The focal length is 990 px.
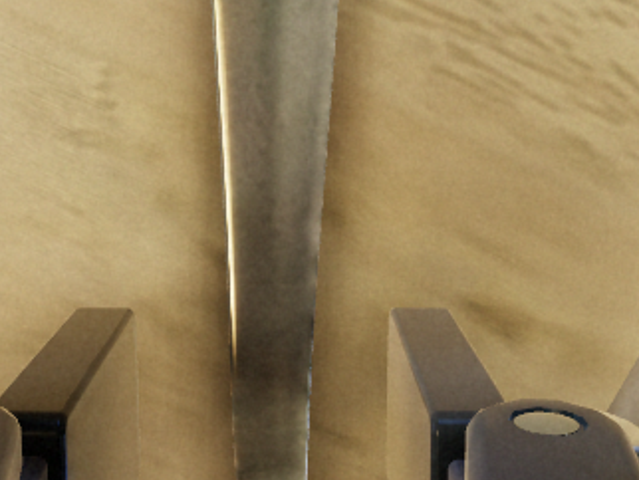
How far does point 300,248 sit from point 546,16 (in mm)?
41

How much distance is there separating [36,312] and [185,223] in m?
0.023

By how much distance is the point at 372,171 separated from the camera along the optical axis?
12.5 cm

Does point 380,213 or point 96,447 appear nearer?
point 96,447

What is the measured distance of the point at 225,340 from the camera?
13.0cm

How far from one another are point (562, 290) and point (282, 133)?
0.140 ft

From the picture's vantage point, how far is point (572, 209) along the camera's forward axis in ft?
0.414

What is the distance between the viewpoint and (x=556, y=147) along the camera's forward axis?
124 millimetres

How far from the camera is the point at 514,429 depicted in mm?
71

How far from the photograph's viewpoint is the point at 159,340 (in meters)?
0.130

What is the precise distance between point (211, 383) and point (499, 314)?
39 millimetres

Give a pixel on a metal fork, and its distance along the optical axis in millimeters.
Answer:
(268,129), 116 millimeters

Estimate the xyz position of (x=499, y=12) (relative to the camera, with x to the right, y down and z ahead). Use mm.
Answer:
(22, -28, 121)

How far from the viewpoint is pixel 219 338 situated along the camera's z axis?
0.426 feet

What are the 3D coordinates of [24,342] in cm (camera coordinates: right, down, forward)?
(-3.9, 1.4, 13.0)

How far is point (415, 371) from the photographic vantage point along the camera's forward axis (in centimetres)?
9.3

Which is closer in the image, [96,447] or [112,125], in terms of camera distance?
[96,447]

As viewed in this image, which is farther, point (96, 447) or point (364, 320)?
point (364, 320)
